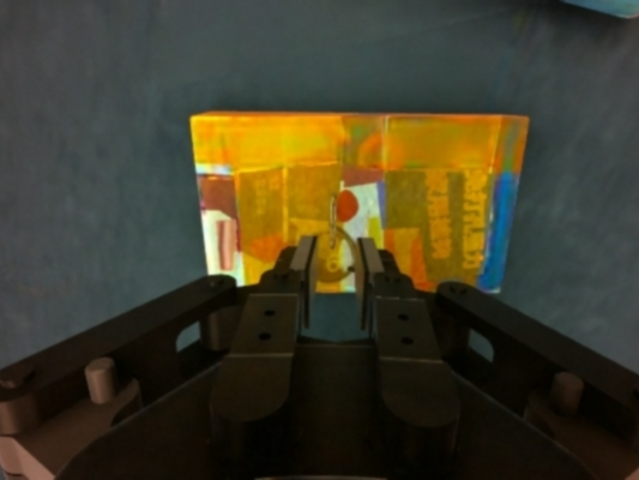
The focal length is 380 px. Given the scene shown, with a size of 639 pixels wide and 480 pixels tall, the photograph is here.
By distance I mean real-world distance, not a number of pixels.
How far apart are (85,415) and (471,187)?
161 mm

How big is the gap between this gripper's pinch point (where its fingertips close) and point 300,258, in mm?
27

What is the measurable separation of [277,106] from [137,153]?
0.080 meters

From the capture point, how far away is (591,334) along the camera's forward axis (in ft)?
0.742

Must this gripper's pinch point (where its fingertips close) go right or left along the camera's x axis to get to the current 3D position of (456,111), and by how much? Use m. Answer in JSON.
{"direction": "right", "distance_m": 0.062}

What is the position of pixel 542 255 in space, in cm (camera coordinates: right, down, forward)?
(12.8, 0.9, 21.1)

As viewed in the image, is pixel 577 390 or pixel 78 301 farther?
pixel 78 301

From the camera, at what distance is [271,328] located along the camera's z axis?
0.261 feet

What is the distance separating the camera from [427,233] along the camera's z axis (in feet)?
0.590

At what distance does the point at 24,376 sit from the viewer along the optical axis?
0.232 feet

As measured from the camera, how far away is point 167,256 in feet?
0.739

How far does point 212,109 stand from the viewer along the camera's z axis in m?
0.196

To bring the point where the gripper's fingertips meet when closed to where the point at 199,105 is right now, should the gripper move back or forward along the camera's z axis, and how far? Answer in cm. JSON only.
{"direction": "forward", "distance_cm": 4.2}

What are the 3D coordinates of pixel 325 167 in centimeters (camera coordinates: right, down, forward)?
(0.3, -3.3, 17.2)

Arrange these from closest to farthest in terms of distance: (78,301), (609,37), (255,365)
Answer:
(255,365) < (609,37) < (78,301)

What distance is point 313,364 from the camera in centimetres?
7.8

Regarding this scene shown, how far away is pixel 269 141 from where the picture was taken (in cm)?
17.0

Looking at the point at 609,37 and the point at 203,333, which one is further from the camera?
the point at 609,37

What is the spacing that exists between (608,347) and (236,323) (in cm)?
24.1

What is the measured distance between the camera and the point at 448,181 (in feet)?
0.561

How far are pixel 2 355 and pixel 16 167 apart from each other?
130mm

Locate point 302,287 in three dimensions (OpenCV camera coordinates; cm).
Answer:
(-0.5, 1.5, 11.9)

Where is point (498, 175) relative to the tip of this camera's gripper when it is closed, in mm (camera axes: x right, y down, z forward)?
(75, -39, 15)

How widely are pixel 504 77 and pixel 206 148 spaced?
0.147 meters

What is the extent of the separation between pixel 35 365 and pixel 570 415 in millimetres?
105

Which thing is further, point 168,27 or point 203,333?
point 168,27

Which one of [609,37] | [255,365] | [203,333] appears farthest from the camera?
[609,37]
